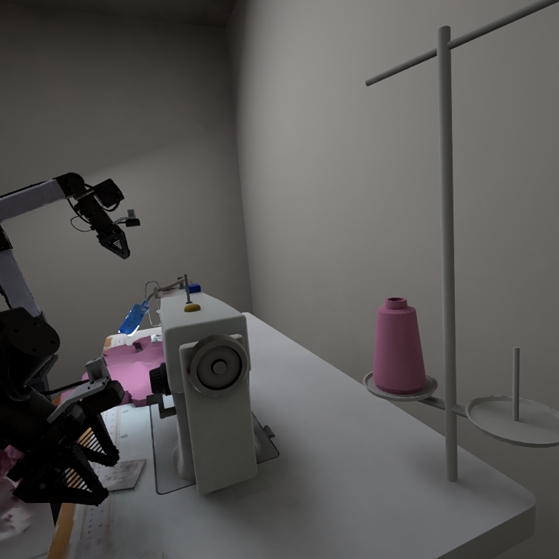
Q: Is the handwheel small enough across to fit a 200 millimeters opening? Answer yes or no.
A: Yes
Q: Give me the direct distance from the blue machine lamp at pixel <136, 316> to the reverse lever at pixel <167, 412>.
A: 306 millimeters
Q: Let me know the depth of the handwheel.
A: 439 millimeters
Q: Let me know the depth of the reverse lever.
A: 500 millimeters
